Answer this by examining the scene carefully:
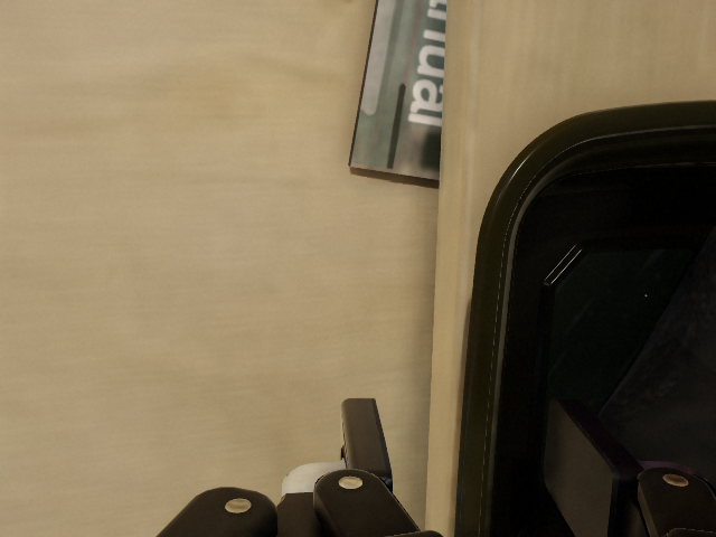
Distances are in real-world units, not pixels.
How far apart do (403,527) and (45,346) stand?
157 mm

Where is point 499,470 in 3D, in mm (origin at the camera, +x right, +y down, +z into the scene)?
(45, 65, 234)

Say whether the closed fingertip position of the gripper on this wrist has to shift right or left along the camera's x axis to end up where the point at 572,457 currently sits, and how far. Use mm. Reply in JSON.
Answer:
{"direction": "right", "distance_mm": 21}

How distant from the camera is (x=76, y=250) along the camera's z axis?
8.67 inches

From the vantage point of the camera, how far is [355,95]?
0.233 m

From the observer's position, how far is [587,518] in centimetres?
14.1

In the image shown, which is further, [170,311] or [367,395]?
[367,395]

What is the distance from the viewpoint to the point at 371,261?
0.248 meters

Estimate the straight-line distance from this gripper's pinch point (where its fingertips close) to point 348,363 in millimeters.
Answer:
91

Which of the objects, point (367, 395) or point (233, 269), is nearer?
point (233, 269)

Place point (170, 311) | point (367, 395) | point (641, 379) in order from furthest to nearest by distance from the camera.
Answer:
1. point (367, 395)
2. point (170, 311)
3. point (641, 379)

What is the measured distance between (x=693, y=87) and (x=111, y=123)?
17.7 cm

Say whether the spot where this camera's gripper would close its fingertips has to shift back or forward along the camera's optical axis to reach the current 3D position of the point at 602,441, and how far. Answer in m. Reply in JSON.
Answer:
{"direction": "back", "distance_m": 0.026}

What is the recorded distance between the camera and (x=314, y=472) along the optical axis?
13.2 centimetres

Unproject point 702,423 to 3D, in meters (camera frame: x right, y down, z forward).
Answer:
(0.092, 0.041, 0.195)

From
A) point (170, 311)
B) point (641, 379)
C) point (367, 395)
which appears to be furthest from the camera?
point (367, 395)

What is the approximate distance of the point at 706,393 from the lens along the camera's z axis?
0.199 metres

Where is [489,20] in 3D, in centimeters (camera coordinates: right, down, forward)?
(3.6, -6.9, 20.3)

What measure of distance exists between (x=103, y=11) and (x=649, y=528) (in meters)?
0.188

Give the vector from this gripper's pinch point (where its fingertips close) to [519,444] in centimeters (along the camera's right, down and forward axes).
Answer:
(2.8, 1.9, 6.6)

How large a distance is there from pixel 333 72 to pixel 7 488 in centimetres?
16.7

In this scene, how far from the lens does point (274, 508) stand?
0.113 meters

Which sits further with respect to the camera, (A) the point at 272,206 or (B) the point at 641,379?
(A) the point at 272,206

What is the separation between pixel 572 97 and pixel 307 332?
11.3 cm

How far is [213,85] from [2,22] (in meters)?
0.059

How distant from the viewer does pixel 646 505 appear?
11.7 cm

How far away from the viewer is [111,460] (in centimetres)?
23.9
